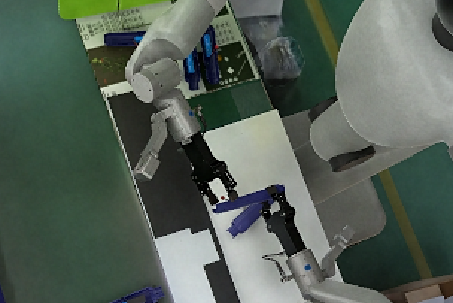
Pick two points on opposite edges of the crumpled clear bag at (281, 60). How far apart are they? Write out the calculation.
Physical size: about 16.4 cm
Edge pixels: (275, 40), (288, 82)
Size in pixels = sqrt((288 - 275)^2 + (82 - 40)^2) = 44 px
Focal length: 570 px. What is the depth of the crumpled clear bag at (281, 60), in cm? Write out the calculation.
Distance from the camera = focal length * physical size / size in pixels = 570 * 16.4 / 44 = 212.5 cm
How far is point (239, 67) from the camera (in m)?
1.403
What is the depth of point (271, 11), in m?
2.121
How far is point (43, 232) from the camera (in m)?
1.243
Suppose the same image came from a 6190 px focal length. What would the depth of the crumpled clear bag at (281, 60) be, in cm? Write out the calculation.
Distance from the camera = focal length * physical size / size in pixels = 6190 * 16.4 / 44 = 2307.2 cm
